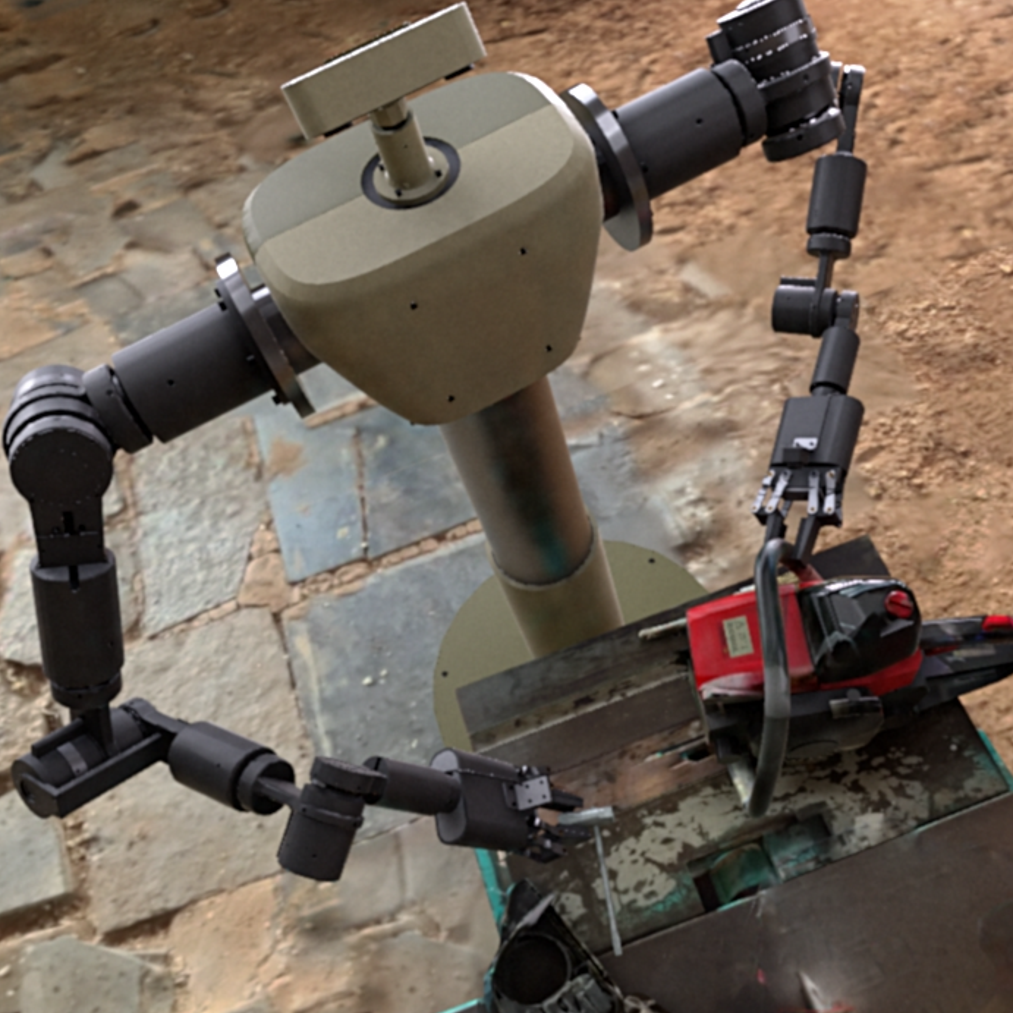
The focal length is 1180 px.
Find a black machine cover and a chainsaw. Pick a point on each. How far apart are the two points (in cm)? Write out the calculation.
Black machine cover: at (581, 1003), depth ~ 127.8 cm
Chainsaw: at (834, 622), depth ~ 125.5 cm
Difference across the image ~ 49.6 cm
Depth difference = 127.8 - 125.5 = 2.3 cm
Straight-line distance = sqrt(difference across the image**2 + depth difference**2) = sqrt(49.6**2 + 2.3**2) = 49.7 cm
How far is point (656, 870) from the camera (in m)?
1.375
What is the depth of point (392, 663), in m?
2.611
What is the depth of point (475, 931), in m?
2.275
